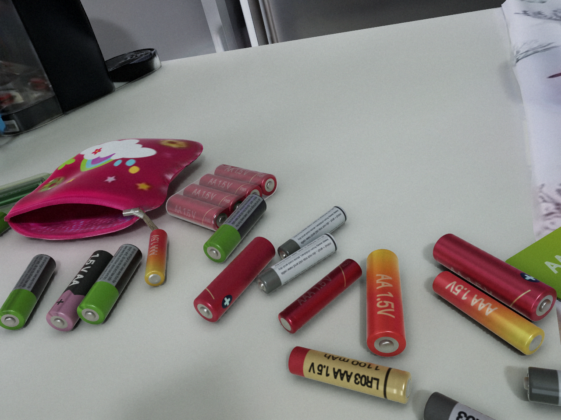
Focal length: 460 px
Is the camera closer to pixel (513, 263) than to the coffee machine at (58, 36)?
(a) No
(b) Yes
(b) Yes
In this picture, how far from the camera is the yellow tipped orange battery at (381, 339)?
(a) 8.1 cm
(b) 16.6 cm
(b) 16.6 cm
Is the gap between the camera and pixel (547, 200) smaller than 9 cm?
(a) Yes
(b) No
(b) No
